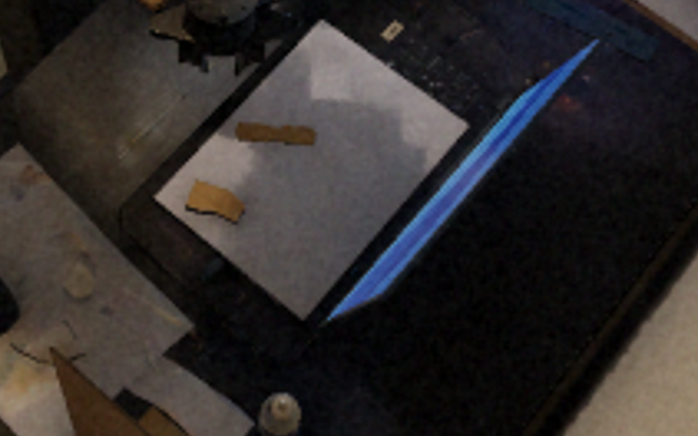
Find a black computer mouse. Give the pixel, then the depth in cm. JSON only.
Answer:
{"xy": [1, 305], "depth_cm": 134.0}

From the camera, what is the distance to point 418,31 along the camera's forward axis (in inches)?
59.02

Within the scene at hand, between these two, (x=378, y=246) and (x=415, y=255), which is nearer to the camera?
(x=415, y=255)

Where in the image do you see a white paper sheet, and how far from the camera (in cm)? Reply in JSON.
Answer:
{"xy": [349, 166], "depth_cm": 142.7}

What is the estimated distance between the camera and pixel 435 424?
4.504ft

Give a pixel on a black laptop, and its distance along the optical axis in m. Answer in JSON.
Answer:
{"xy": [487, 97], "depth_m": 1.477}

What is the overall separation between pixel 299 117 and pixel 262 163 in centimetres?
7.1

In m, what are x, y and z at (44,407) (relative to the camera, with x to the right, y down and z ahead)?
(-0.317, 0.198, 1.331)

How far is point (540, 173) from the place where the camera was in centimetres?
148.7

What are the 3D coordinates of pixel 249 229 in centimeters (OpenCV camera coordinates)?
(-10.8, 1.3, 138.9)

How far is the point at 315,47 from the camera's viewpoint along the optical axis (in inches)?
58.11

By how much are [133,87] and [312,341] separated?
0.364 metres

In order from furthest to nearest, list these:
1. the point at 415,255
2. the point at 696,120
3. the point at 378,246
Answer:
the point at 696,120
the point at 378,246
the point at 415,255

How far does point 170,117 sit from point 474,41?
0.368 meters

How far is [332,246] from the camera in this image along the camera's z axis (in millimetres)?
1392

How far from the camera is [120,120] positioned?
57.49 inches

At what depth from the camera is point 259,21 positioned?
51.47 inches

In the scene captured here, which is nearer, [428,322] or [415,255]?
[415,255]

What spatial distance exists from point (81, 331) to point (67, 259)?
0.275 ft

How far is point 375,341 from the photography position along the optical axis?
1398 millimetres
